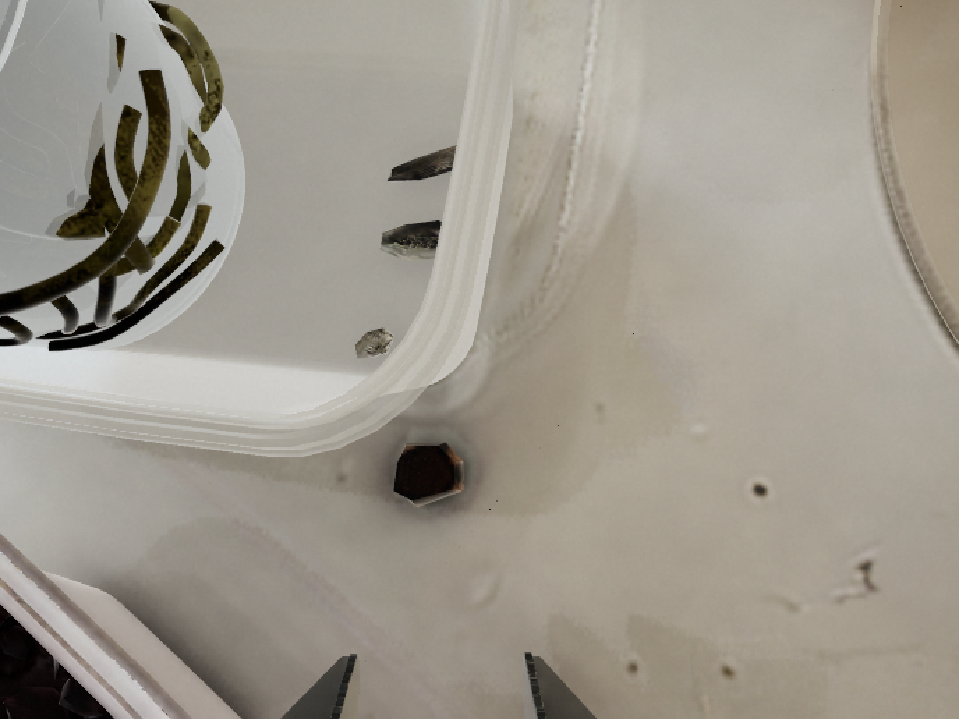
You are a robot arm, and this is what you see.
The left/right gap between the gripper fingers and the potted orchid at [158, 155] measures 0.055 m left.
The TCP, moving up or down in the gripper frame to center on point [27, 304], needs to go 0.044 m up.
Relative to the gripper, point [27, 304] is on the left.
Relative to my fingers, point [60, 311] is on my left.
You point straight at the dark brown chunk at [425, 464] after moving 0.004 m left and 0.002 m up.
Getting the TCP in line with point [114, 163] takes 0.064 m left and 0.071 m up.
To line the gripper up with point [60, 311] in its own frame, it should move 0.080 m left and 0.040 m up.
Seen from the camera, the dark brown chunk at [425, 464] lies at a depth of 0.238 m.
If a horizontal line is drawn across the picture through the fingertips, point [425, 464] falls above it.
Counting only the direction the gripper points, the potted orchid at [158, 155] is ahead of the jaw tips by 0.063 m.
